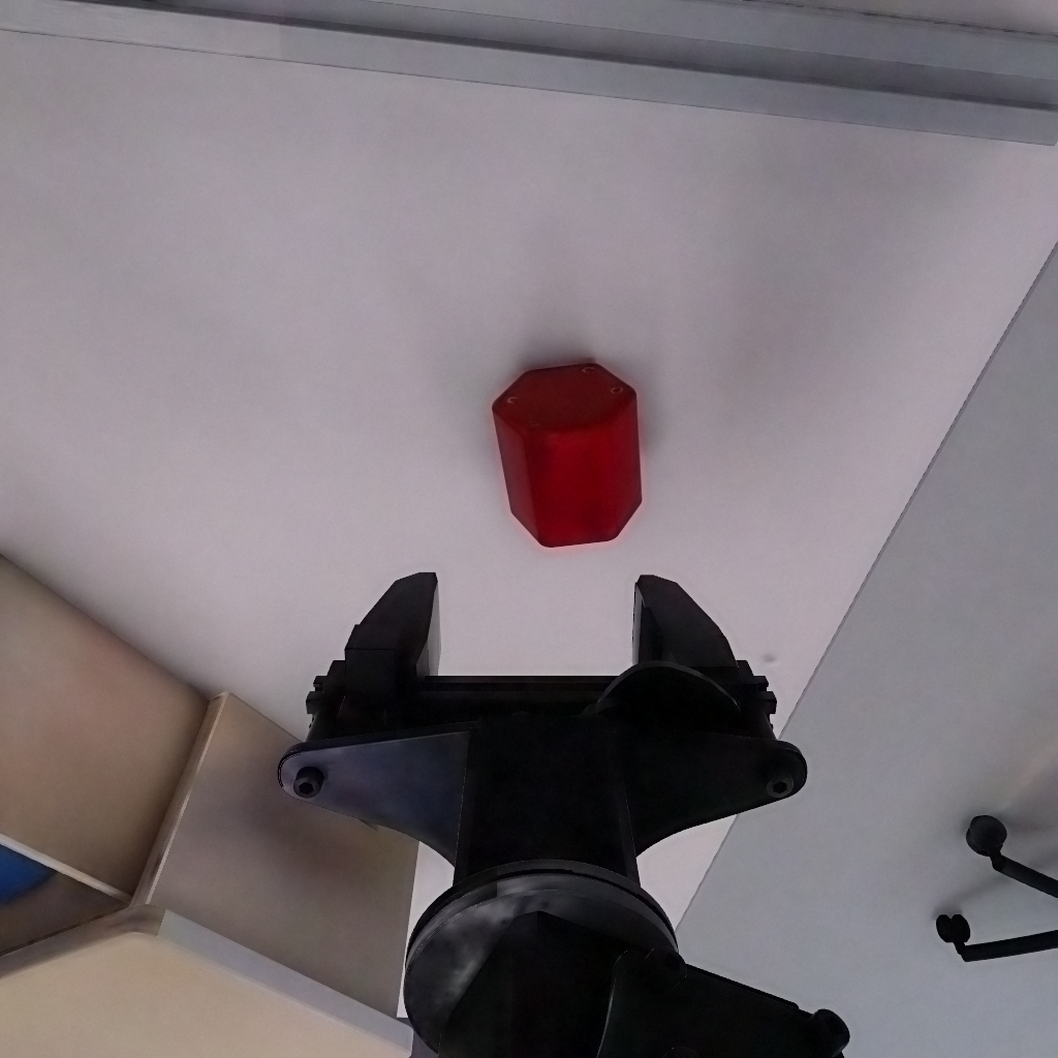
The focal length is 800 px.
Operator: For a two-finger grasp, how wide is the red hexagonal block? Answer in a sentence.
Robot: To fit around the red hexagonal block, the fingers should spread 4.2 cm.
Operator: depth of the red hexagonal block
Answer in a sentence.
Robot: The distance between the lens and the red hexagonal block is 22.0 cm.
